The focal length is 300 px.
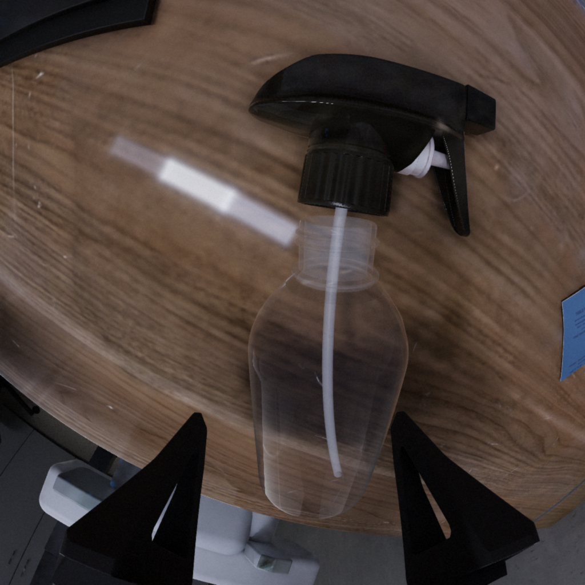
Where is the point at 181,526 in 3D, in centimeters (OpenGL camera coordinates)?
(-4.3, -9.2, -8.7)

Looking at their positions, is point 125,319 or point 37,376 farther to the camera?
point 37,376

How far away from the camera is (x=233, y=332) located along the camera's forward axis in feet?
0.472

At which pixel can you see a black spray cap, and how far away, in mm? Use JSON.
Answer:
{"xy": [432, 115], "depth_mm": 82}

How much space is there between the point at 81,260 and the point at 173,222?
0.196 ft

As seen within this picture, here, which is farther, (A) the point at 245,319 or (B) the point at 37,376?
(B) the point at 37,376

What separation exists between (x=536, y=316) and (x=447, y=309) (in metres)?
0.069

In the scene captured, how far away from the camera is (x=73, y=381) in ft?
0.536

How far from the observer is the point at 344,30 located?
8.9 cm

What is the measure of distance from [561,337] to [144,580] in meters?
0.250

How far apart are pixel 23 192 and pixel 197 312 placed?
127mm

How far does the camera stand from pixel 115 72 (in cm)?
9.4

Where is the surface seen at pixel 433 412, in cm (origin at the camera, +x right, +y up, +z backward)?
(8.9, -7.6, -16.6)

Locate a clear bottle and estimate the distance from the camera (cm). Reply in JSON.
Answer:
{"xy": [337, 425], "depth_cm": 8.7}

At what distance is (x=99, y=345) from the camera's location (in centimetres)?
15.0

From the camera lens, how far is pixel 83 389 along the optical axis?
0.544 ft

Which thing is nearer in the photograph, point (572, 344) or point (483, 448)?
point (572, 344)

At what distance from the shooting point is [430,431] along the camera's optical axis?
17.3 centimetres

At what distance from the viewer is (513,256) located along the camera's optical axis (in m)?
0.126
